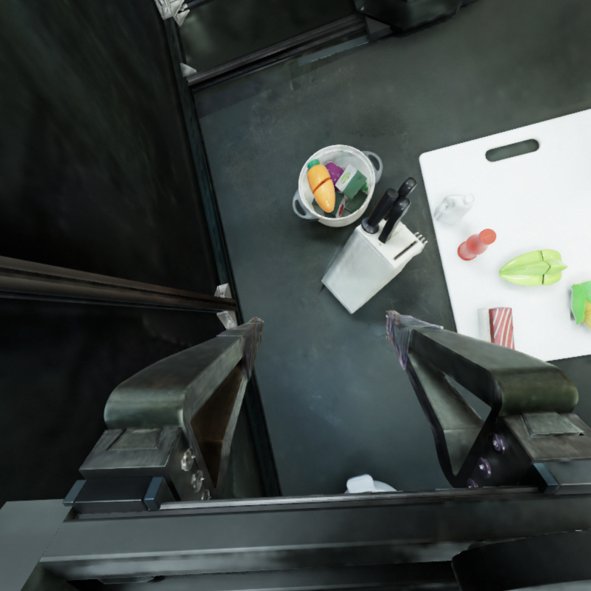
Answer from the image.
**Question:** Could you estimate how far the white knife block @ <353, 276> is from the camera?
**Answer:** Somewhere near 0.384 m.

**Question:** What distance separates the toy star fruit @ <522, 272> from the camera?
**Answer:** I'd estimate 0.376 m.

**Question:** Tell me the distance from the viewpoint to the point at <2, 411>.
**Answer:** The camera is 0.172 m from the point at <2, 411>.

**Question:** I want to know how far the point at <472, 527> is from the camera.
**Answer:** It's roughly 0.049 m from the lens.

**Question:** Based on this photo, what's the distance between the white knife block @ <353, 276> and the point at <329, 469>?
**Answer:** It comes to 0.322 m.

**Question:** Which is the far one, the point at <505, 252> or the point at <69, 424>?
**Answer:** The point at <505, 252> is further away.

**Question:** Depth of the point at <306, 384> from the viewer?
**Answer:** It's roughly 0.464 m from the lens.

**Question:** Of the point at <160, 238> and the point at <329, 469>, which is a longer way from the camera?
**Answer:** The point at <329, 469> is deeper.

